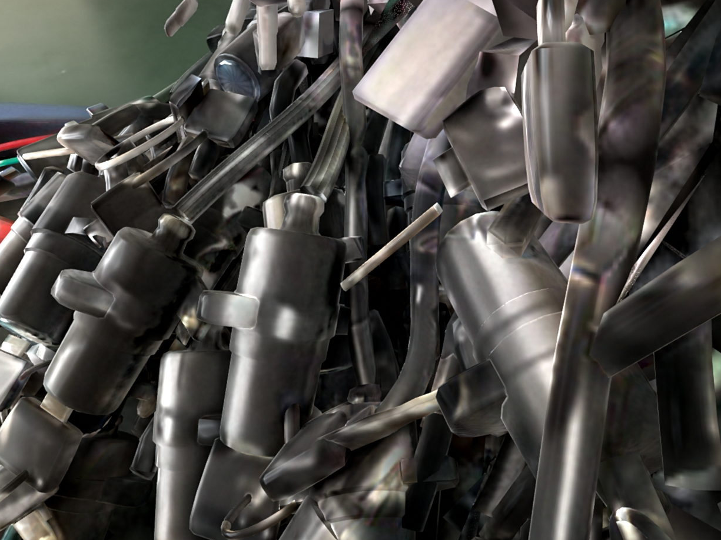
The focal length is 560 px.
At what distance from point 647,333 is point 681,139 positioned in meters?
0.08

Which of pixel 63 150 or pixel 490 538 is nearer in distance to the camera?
pixel 490 538

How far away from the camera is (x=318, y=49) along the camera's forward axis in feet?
0.58

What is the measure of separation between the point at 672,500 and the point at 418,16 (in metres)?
0.09

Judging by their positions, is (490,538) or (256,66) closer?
(490,538)

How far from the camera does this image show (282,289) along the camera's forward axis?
0.413ft

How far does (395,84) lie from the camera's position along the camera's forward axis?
0.295 feet

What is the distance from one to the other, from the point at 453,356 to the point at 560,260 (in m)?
0.03

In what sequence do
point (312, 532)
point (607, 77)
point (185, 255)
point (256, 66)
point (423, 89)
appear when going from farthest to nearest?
point (256, 66), point (185, 255), point (312, 532), point (423, 89), point (607, 77)

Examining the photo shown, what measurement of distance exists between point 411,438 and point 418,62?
78mm

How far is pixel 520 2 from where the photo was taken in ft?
0.22

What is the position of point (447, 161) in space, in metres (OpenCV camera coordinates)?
(0.014, -0.017, 0.090)

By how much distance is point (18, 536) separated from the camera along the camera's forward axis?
17.4cm

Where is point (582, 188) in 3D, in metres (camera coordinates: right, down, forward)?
(0.020, -0.007, 0.049)

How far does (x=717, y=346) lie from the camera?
0.346 ft

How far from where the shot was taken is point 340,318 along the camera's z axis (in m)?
0.14

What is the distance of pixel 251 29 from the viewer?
18.6 centimetres
